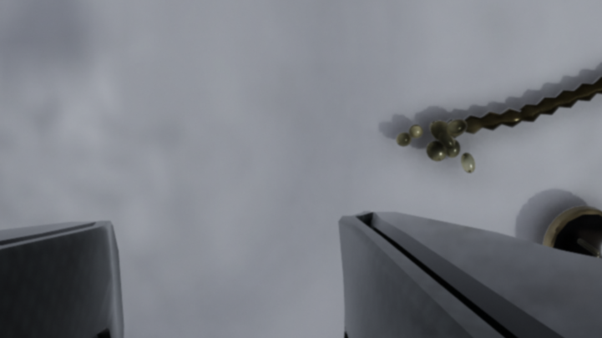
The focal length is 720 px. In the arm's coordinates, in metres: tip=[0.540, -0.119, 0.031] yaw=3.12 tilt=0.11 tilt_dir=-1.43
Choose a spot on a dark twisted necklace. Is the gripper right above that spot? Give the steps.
Dark twisted necklace: pixel (563, 98)
Where the gripper would land: (286, 151)
Error right in the image ≈ 0.049 m
Error up in the image ≈ 0.011 m
Image right, in the arm's axes = (cos(yaw), sin(yaw)) = (cos(3.12), sin(3.12)) = (-1.000, 0.022)
Image up, in the arm's axes = (-sin(yaw), cos(yaw)) = (-0.022, -1.000)
Move = error right × image right + error up × image up = 0.049 × (-1.000, 0.022) + 0.011 × (-0.022, -1.000) = (-0.049, -0.010) m
Goal = tip + move = (0.540, -0.119) + (-0.049, -0.010) = (0.491, -0.129) m
Length of the move = √((-0.049)² + (-0.010)²) = 0.050 m
Lined up (within 0.02 m)? 0.050 ≥ 0.02, so no
